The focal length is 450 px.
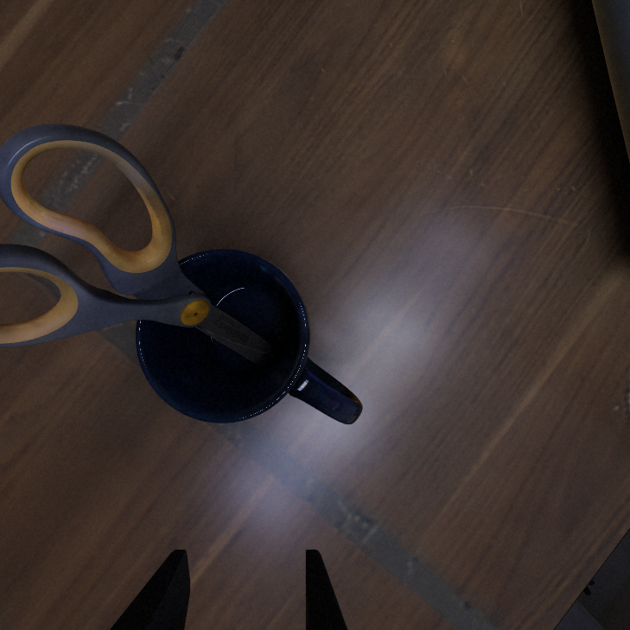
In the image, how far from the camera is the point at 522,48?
12.49 inches

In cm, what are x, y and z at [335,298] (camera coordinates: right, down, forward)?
(1.4, -1.3, 31.9)

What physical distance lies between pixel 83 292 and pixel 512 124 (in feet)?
0.996

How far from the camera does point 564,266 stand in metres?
0.323

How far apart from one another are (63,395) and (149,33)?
0.269 metres

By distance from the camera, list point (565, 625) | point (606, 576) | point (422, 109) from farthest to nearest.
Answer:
point (606, 576), point (565, 625), point (422, 109)

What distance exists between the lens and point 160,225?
0.174 m

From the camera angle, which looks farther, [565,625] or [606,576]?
[606,576]

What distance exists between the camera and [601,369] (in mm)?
325

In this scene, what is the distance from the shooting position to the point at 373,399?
1.056 feet

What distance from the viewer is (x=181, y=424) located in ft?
1.047

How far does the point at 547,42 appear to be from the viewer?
1.042 feet

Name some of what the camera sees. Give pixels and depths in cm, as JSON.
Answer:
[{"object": "scissors", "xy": [154, 283], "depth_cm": 19.2}]

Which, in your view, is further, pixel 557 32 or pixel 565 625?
pixel 565 625

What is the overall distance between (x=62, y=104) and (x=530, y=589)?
478 millimetres

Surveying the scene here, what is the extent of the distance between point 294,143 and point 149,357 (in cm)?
18.5

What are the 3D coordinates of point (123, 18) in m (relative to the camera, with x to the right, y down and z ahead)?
(-0.141, -0.217, 0.310)

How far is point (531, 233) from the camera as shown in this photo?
0.321m
